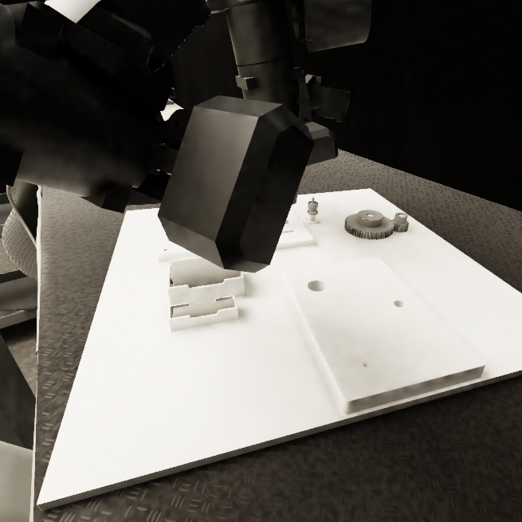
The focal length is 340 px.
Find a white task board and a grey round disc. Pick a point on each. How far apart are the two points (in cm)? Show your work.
White task board: pixel (301, 361), depth ≈ 25.3 cm
Grey round disc: pixel (363, 229), depth ≈ 42.5 cm
Difference in the image plane ≈ 13.5 cm
Depth difference = 42.5 − 25.3 = 17.2 cm
Total distance = √(difference in the image plane² + depth difference²) = √(13.5² + 17.2²) = 21.9 cm
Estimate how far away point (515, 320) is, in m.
0.296
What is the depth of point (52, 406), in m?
0.226
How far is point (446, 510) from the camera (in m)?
0.178
